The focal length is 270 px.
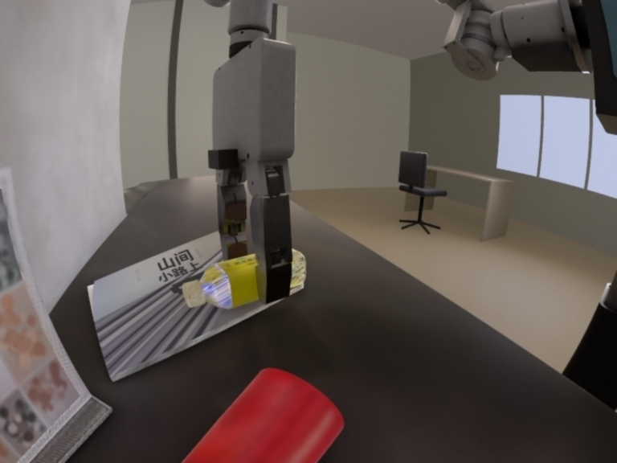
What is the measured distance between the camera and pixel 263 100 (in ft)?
0.762

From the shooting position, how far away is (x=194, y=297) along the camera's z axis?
30.4cm

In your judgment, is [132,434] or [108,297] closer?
[132,434]

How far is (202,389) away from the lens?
21.7cm

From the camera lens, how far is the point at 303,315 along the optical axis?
0.346 metres

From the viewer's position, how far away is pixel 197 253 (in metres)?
0.465

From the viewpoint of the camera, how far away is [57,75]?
28.0 cm

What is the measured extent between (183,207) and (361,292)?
2.454 ft

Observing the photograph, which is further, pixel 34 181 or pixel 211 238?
pixel 211 238

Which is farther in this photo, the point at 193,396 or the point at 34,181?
the point at 34,181

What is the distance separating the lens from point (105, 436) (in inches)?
5.51

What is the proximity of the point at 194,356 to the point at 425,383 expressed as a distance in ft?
0.795

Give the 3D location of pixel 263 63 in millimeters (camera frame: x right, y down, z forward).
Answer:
(-42, -157, 220)

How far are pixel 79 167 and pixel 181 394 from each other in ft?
1.694

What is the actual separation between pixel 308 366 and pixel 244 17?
39.0 centimetres

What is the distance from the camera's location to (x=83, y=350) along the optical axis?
228mm

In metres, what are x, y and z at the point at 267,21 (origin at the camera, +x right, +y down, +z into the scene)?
(-0.049, -0.247, 0.254)

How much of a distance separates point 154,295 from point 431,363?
37.4cm

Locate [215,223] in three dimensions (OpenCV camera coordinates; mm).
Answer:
(-255, -21, 725)

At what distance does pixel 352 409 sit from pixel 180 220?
0.712 metres

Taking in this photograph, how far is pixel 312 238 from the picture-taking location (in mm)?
631

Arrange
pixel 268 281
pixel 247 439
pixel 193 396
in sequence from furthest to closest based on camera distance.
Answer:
pixel 268 281 > pixel 193 396 > pixel 247 439

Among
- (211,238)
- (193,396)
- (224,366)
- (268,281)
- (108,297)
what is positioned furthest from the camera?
(211,238)
